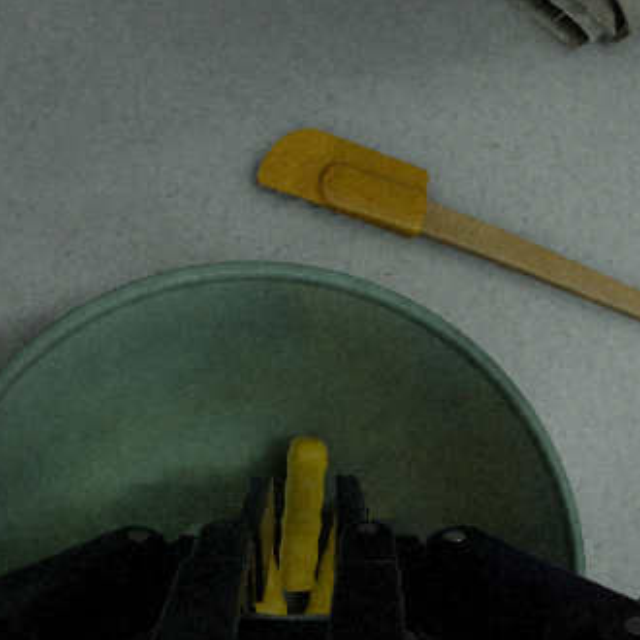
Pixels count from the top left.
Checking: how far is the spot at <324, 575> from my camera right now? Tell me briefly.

7.7 inches or so.

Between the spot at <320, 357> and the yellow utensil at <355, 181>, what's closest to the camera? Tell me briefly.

Should be the spot at <320, 357>.

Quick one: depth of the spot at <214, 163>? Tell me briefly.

Close to 9.8 inches.

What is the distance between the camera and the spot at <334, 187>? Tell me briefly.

It's roughly 9.8 inches from the lens.

